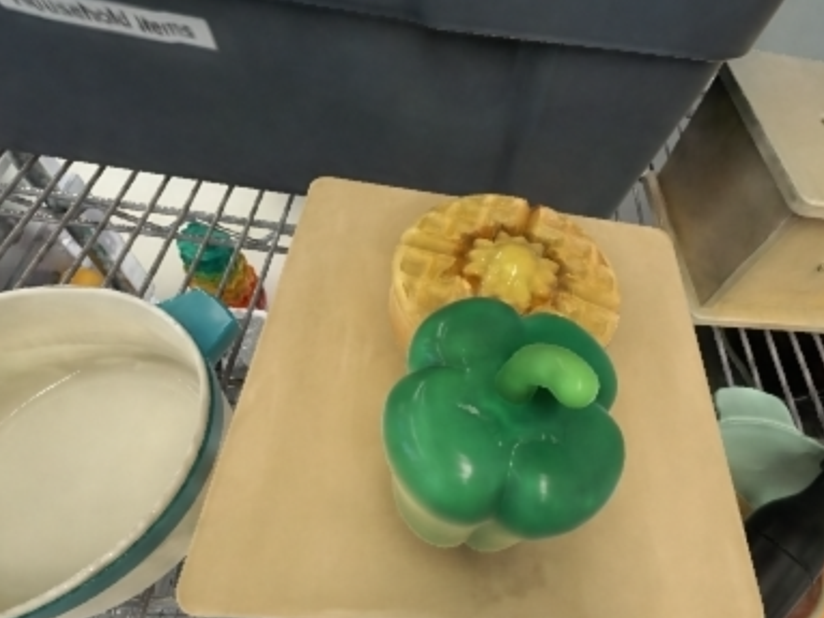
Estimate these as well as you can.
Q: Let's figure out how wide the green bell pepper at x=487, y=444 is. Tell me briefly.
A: 42 mm wide.
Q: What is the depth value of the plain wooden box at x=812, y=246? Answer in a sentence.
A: The camera is 279 mm from the plain wooden box at x=812, y=246.
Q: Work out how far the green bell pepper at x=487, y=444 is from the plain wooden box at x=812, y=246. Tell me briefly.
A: About 288 mm.
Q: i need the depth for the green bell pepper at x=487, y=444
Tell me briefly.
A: 78 mm, roughly.
